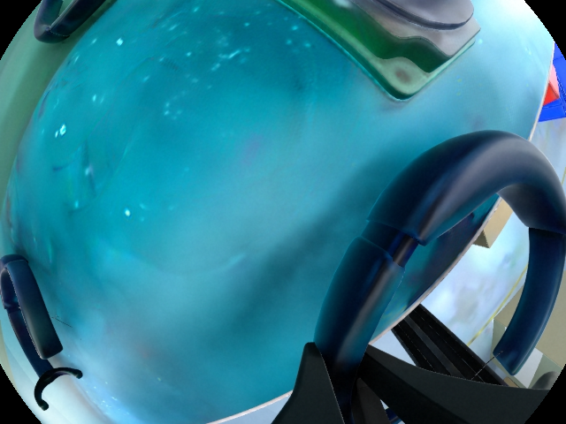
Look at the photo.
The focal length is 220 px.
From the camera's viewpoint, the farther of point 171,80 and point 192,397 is point 192,397.
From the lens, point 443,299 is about 91.3 centimetres away.
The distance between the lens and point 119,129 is 10.7 centimetres.
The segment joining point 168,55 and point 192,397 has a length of 25.8 centimetres.
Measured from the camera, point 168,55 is 10.1 centimetres away.
